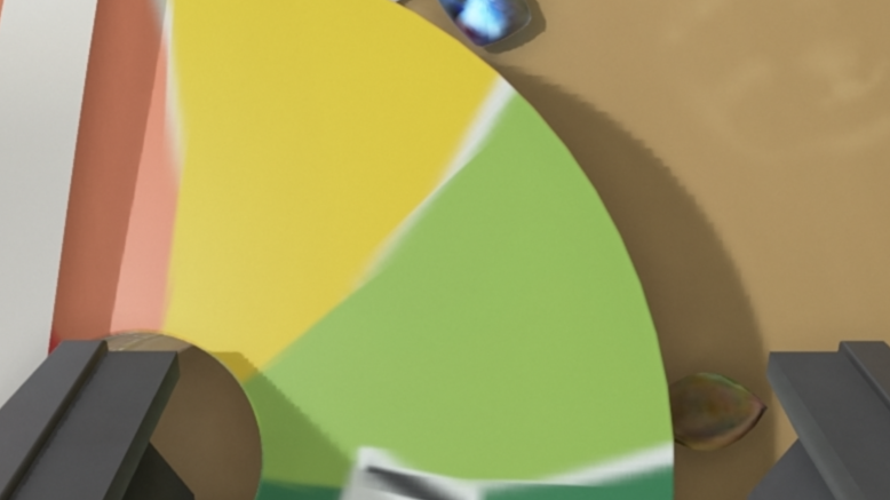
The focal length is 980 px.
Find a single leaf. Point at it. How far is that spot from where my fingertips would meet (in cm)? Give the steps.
Where the fingertips would meet: at (469, 407), depth ≈ 11.2 cm
Single leaf: at (697, 415), depth ≈ 14.3 cm
Ahead = object depth − fingertip depth = 14.3 − 11.2 = 3.1 cm
Right of the fingertips ≈ 3.4 cm
Down from the fingertips ≈ 0.6 cm
Straight-line distance = √(ahead² + right² + down²) = √(3.1² + 3.4² + 0.6²) = 4.6 cm
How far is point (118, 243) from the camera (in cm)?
11.2
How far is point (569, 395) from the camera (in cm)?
10.8
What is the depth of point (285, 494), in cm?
10.8
